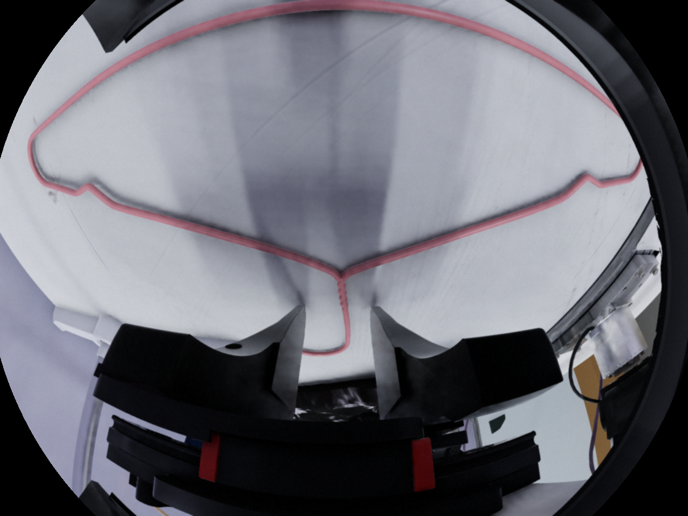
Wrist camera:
In this picture, how far from the camera is the pink hanger at [417, 12]? Round it.
It's 5 cm away.
Pick the nearer of the spot at [364, 203] and the spot at [332, 121].
The spot at [332, 121] is nearer.
Which sits closer to the camera, the spot at [107, 279] or the spot at [385, 413], in this frame?
The spot at [385, 413] is closer.
Is it the spot at [567, 258] or the spot at [606, 203] that's closer to the camera?
the spot at [606, 203]
Looking at this photo, what's the depth of the spot at [410, 205]? Round it.
Estimated at 10 cm.
